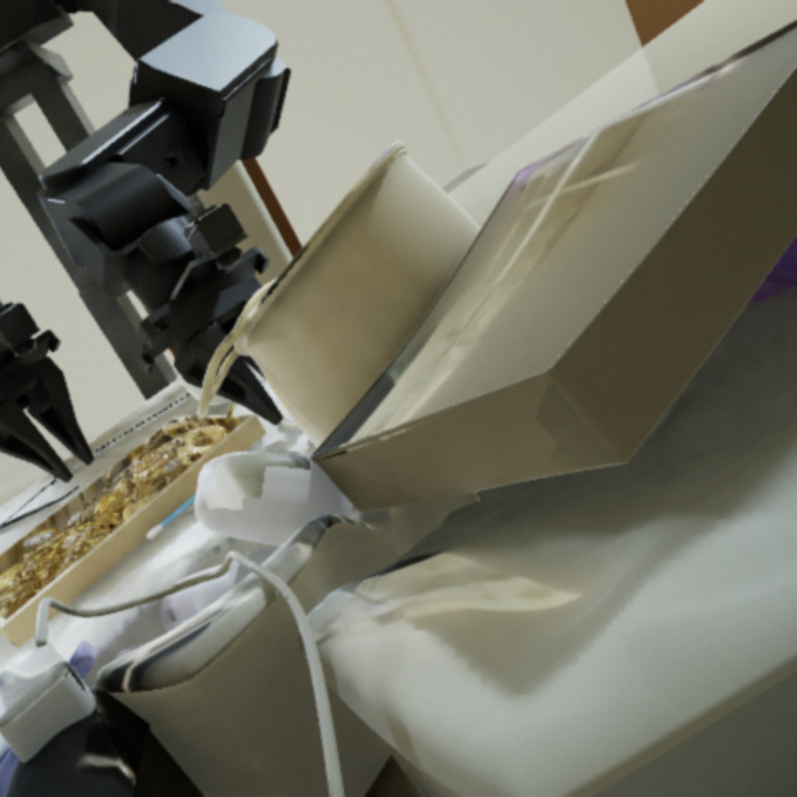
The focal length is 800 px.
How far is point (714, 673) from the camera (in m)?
0.17
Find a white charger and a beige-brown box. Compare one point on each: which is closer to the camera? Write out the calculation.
White charger: pixel (40, 679), depth ~ 27.6 cm
Beige-brown box: pixel (660, 226), depth ~ 23.3 cm
Depths: 23.3 < 27.6
Answer: beige-brown box
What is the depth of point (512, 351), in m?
0.24
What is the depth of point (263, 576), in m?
0.27
